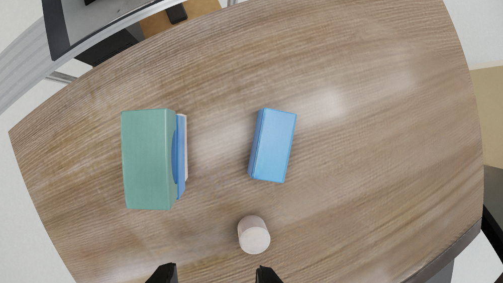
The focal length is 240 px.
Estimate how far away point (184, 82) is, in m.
0.217
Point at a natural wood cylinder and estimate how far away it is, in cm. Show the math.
Location: (258, 241)
Endpoints: (238, 239), (267, 229)
Size in pixels = √((267 − 238)² + (239 − 229)²) = 31 px
True size ≈ 2.7 cm
Distance from the camera = focal length × true size ÷ size in pixels = 240 × 2.7 ÷ 31 = 20.9 cm
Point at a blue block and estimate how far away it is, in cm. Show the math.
Location: (273, 149)
Endpoints: (265, 180), (278, 110)
Size in pixels = √((278 − 265)² + (180 − 110)²) = 71 px
True size ≈ 6.0 cm
Distance from the camera = focal length × true size ÷ size in pixels = 240 × 6.0 ÷ 71 = 20.3 cm
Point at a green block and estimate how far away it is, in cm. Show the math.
Location: (154, 159)
Endpoints: (147, 109), (150, 209)
Size in pixels = √((150 − 147)² + (209 − 109)²) = 100 px
True size ≈ 6.1 cm
Distance from the camera = focal length × true size ÷ size in pixels = 240 × 6.1 ÷ 100 = 14.6 cm
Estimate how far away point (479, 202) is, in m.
0.238
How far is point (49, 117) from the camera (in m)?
0.222
